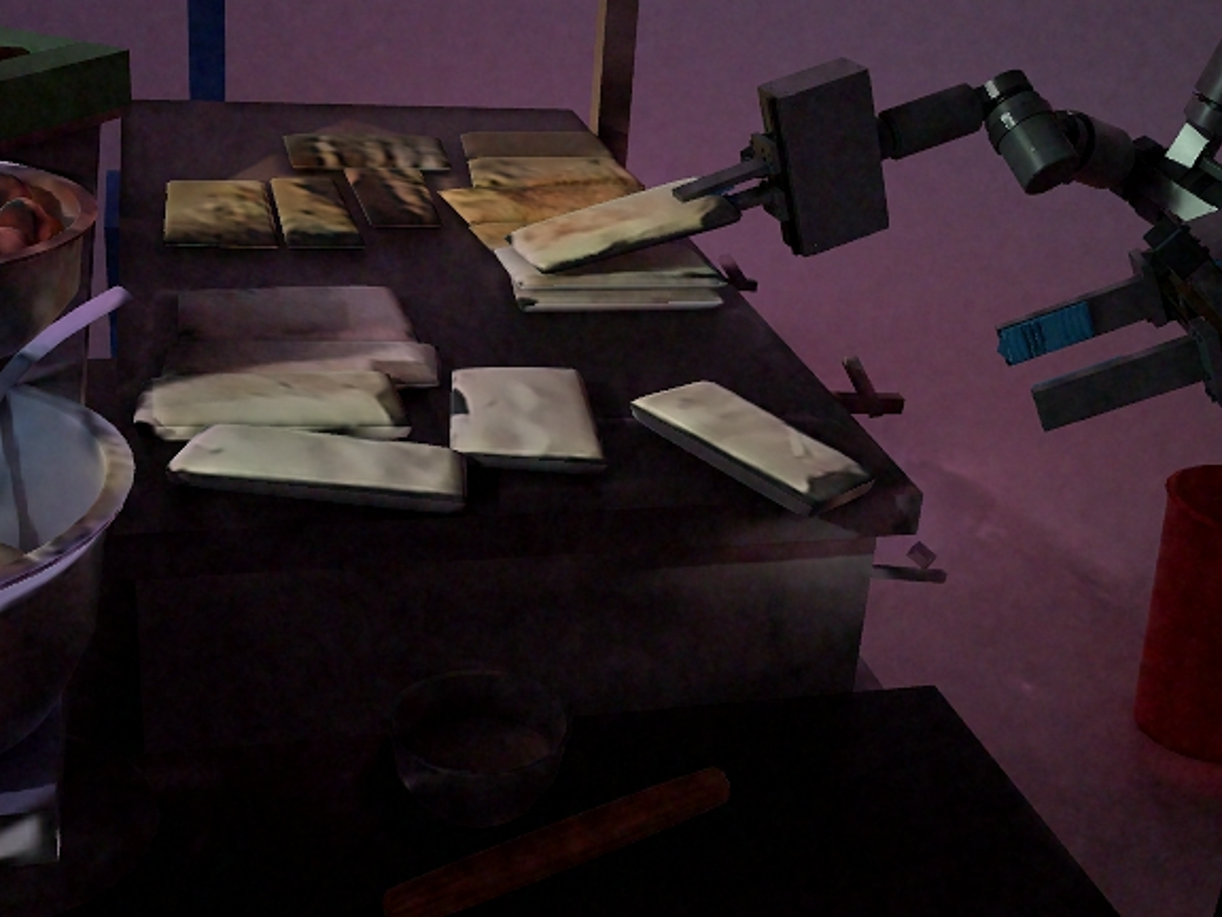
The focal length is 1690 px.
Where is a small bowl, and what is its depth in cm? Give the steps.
Position in the image: (474, 744)
Endpoints: (393, 748), (563, 748)
Apparent span = 563 − 393 = 170 px
True span ≈ 9.7 cm
Depth = focal length × true span / apparent span = 1690 × 9.7 / 170 = 96.4 cm
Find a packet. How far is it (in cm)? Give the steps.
Position in the image: (607, 221)
Endpoints: (520, 254), (725, 197)
Apparent span = √((725 − 520)² + (254 − 197)²) = 213 px
True span ≈ 17.3 cm
Depth = focal length × true span / apparent span = 1690 × 17.3 / 213 = 137.3 cm
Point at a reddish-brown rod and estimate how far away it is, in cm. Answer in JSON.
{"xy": [440, 890], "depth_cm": 89.2}
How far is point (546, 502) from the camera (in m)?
1.042
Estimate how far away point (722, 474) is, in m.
1.103
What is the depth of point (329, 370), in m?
1.166
